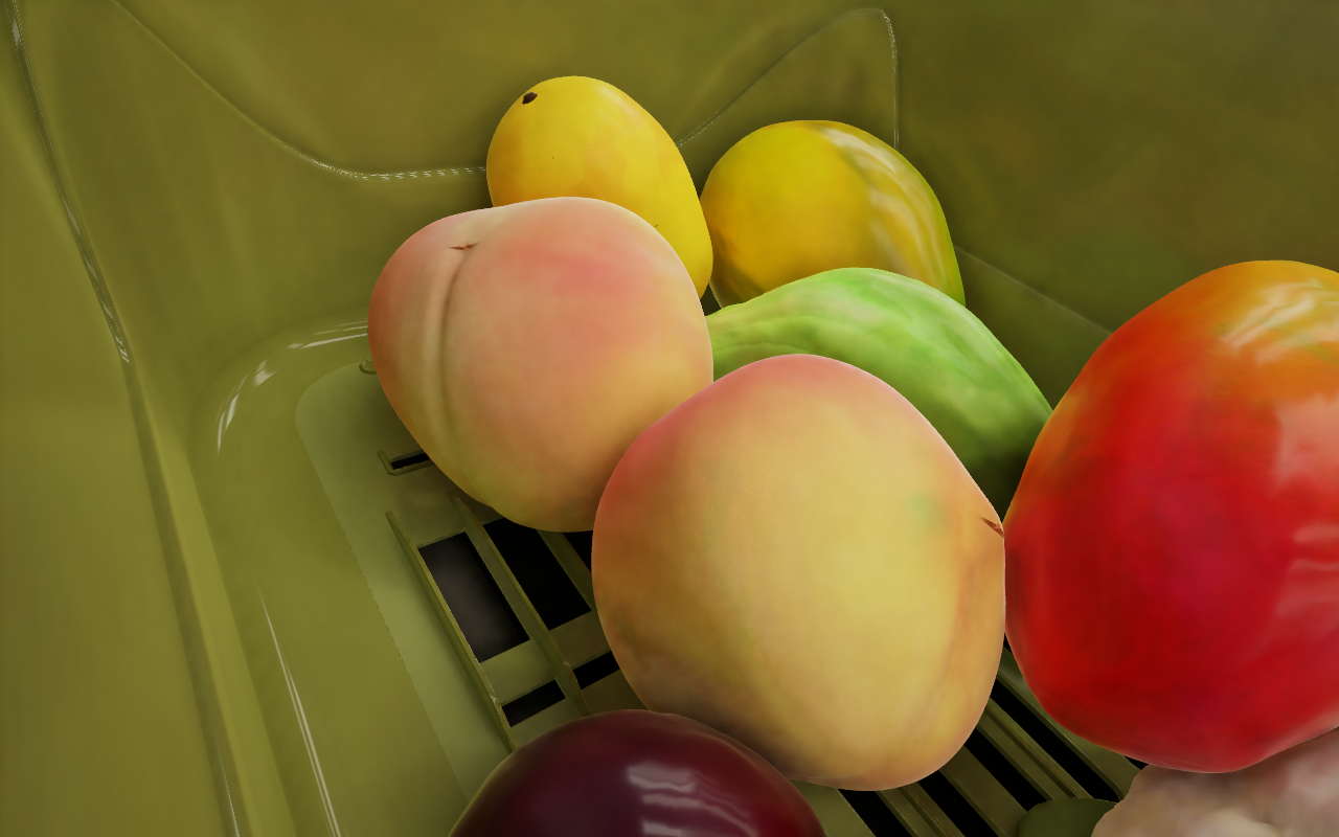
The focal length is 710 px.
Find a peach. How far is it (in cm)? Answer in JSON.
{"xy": [849, 518], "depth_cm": 10.3}
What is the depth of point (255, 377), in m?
0.213
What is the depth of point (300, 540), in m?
0.173
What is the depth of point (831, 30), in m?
0.263
